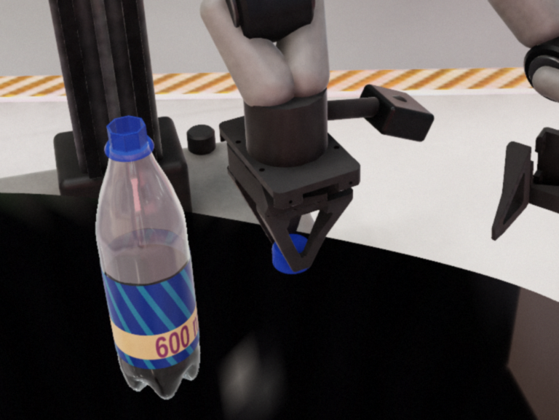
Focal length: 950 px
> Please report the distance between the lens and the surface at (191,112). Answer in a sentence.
From the look of it, the surface at (191,112) is 6.0 feet from the camera.
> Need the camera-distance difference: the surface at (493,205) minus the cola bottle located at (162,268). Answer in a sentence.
From the camera, the surface at (493,205) is more distant than the cola bottle located at (162,268) by 3.0 feet.
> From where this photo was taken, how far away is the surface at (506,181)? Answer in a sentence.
The estimated depth of the surface at (506,181) from the camera is 2.5 feet.
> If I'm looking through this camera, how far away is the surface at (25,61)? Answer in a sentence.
In this image, the depth of the surface at (25,61) is roughly 6.6 feet.
